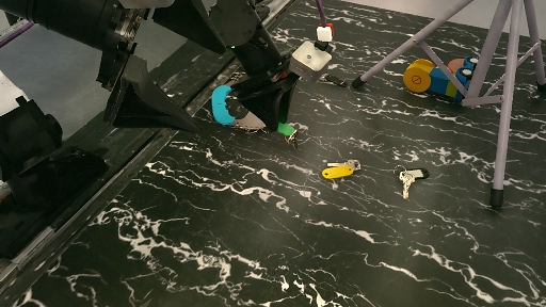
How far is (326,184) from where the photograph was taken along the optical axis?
709 millimetres

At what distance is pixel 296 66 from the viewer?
0.586m

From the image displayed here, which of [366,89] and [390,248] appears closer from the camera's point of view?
[390,248]

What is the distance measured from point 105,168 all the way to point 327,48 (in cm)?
38.9

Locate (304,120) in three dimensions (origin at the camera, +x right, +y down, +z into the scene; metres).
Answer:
(0.056, -0.058, 0.826)

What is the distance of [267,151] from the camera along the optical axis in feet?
2.505

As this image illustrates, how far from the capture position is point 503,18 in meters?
0.691

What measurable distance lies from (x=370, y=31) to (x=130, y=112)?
0.805 meters

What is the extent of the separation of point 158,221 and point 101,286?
0.116 meters

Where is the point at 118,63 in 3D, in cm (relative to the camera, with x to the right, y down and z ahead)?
(-12.9, -7.5, 38.7)

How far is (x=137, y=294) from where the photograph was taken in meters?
0.567

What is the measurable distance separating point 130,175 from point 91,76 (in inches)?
11.48

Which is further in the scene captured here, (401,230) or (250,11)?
(401,230)

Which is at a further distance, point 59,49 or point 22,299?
point 59,49

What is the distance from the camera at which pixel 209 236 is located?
63.4cm

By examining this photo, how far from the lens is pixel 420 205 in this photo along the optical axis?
681 mm

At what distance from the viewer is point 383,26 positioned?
3.612 feet
